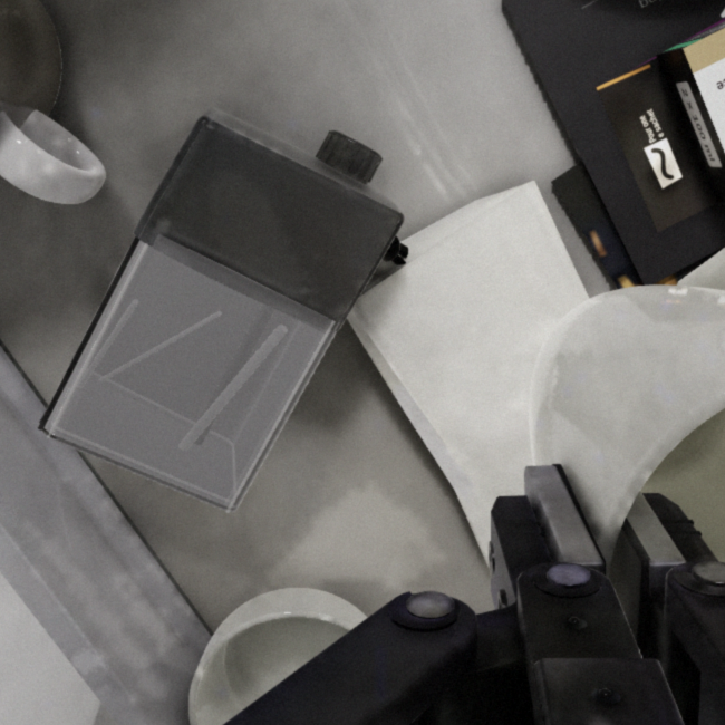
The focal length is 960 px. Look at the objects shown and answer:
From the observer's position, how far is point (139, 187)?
0.436 meters

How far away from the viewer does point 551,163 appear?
1.452ft

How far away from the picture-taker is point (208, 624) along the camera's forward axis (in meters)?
0.491

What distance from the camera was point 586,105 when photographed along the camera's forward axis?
42.9 centimetres

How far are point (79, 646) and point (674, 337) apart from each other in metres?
0.334

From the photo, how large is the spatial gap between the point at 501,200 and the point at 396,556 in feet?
0.607

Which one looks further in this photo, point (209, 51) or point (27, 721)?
point (27, 721)

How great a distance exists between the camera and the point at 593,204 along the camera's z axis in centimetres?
44.3

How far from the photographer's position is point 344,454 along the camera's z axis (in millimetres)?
472

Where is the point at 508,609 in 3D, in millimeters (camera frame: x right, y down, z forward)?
(19, 32, 126)

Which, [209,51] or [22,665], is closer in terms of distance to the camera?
[209,51]

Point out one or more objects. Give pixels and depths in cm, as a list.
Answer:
- leaflet (603, 240): 44.7 cm

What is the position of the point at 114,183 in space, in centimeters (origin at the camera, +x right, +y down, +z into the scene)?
(-11.3, -8.1, 43.5)

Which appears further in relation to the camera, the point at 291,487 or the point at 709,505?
the point at 291,487

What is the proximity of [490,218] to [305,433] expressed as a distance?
0.137 meters

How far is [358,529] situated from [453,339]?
113 millimetres

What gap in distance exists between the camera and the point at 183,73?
42.4 cm

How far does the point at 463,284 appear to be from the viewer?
0.427 m
